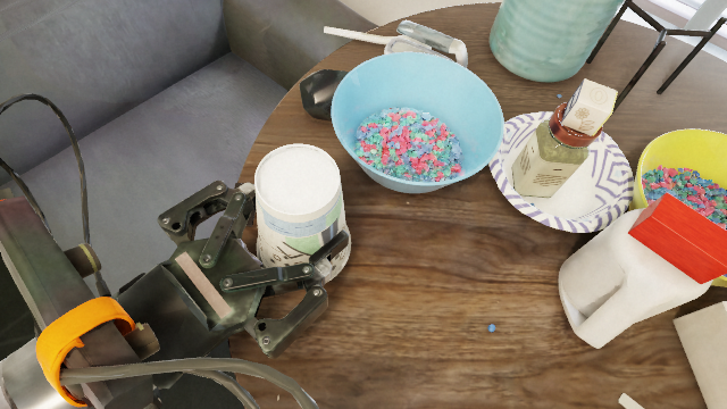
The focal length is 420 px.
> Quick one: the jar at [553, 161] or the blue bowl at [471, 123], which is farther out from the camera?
blue bowl
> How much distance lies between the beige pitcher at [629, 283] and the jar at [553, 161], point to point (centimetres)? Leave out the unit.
13
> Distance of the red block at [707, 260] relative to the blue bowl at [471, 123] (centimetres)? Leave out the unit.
25
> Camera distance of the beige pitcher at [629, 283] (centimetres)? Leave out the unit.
32
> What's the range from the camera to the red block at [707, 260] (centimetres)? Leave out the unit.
30
